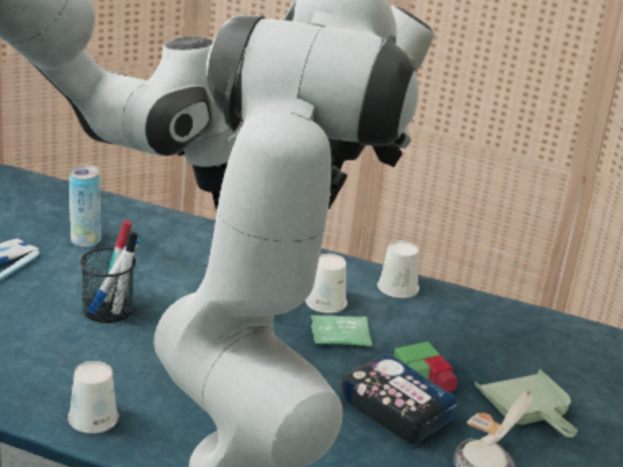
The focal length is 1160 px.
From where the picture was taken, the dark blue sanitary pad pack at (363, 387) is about 1.7 meters away.
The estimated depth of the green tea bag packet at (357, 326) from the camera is 2.0 meters.
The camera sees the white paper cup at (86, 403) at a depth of 1.6 meters.
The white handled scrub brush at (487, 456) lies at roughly 1.6 meters from the camera.
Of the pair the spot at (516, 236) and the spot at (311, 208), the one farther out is the spot at (516, 236).
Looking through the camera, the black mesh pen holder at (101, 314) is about 1.9 meters away.
